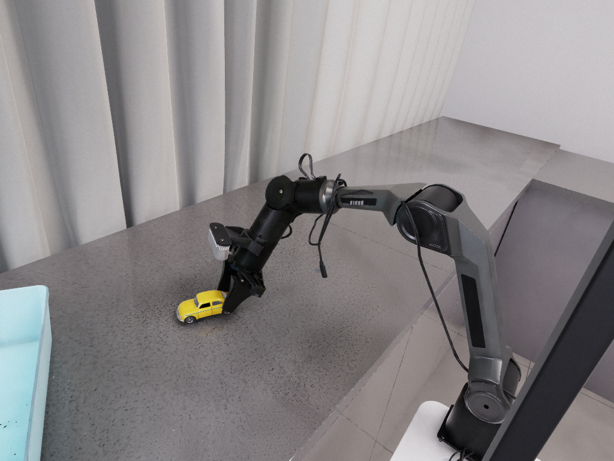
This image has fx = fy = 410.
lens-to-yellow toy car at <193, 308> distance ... 0.73 metres
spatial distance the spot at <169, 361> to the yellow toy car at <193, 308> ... 0.10 metres
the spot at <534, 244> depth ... 1.78 metres
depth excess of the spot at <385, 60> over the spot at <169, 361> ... 1.02 metres
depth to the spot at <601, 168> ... 1.91 metres
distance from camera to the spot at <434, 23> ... 1.91 metres
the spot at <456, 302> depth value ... 1.44 metres
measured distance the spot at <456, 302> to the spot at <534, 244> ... 0.60 metres
